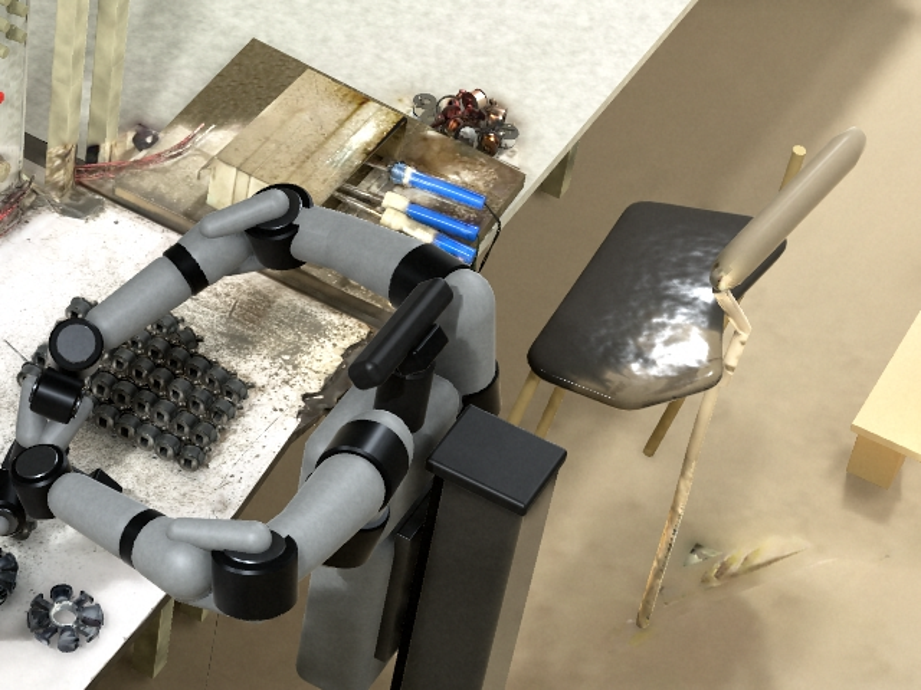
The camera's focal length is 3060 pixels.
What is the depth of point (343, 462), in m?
3.213
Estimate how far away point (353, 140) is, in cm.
416.1
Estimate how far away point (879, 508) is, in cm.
516.6
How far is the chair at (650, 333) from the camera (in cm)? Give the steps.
Actual size: about 27.5 cm
Edge pixels: (565, 294), (733, 371)
Apparent size = sqrt((733 - 565)^2 + (371 - 294)^2) = 185 px
Depth = focal length * actual size / apparent size = 3060 * 27.5 / 185 = 454.9 cm
